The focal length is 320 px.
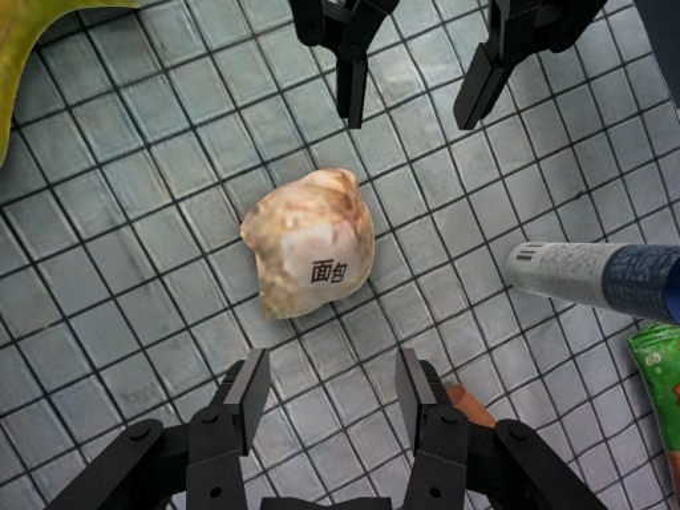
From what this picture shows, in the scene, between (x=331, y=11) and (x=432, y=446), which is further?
(x=331, y=11)

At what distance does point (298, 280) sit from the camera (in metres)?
0.243

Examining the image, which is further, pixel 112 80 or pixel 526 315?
pixel 526 315

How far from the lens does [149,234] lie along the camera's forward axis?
0.833 feet

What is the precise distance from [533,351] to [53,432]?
1.359 feet

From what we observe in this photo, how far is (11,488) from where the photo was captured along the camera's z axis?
247 millimetres

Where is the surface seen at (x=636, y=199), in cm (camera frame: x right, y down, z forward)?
(28.9, -5.4, 31.2)

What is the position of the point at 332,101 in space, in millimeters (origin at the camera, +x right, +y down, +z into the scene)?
(-6, -129, 269)

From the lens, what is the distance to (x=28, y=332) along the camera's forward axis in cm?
24.5

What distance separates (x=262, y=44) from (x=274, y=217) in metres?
0.144

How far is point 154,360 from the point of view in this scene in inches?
10.22

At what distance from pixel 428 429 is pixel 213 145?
0.251 m

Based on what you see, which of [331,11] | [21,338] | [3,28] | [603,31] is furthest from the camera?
[603,31]

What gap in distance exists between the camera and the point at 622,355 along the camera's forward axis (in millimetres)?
319

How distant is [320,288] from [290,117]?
5.66 inches

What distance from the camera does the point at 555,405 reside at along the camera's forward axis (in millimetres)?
311

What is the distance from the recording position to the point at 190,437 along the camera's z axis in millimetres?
92

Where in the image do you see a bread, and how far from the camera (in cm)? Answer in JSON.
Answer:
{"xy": [295, 274], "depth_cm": 24.1}

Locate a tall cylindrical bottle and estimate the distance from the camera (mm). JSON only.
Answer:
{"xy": [612, 271], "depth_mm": 197}
